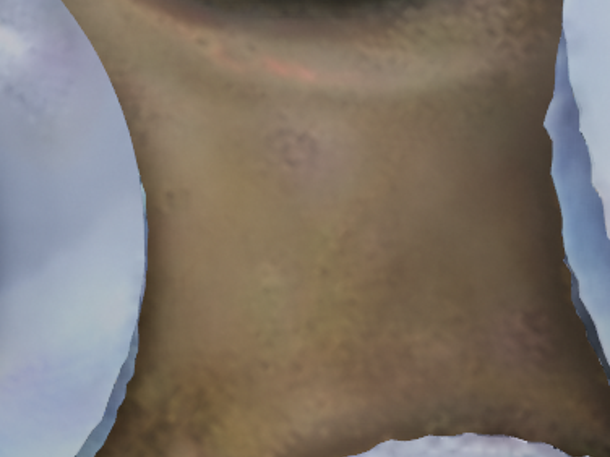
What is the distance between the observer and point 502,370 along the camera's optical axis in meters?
0.172

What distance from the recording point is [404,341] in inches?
6.81

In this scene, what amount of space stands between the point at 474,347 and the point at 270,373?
0.031m

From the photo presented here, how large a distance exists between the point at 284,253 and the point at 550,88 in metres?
0.050

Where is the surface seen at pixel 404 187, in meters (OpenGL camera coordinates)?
(0.016, 0.006, -0.179)

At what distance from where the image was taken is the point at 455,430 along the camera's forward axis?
0.169 m

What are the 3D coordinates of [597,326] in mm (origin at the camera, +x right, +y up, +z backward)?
(33, -11, -129)

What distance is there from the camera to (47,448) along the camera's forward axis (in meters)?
0.152

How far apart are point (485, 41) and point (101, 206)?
0.223 ft

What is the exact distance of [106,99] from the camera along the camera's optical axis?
0.163m

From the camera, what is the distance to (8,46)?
0.166 m

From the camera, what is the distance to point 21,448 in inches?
6.00

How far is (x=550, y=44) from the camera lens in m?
0.185

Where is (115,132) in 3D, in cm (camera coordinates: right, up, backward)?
(-2.7, 1.3, -16.2)

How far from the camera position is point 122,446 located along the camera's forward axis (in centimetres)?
16.9
